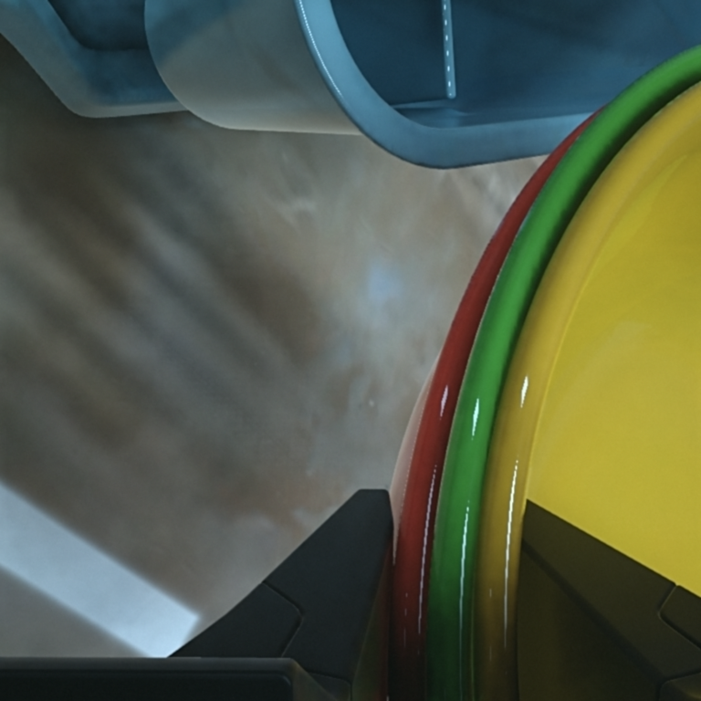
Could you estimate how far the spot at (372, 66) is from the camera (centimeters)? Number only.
22.9
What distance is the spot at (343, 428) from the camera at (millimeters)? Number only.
317
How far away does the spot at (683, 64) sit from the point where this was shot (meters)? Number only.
0.106
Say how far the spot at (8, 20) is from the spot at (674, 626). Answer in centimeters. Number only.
20.5
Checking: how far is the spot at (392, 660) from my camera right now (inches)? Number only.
3.4
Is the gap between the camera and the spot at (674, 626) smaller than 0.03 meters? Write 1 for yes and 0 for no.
0
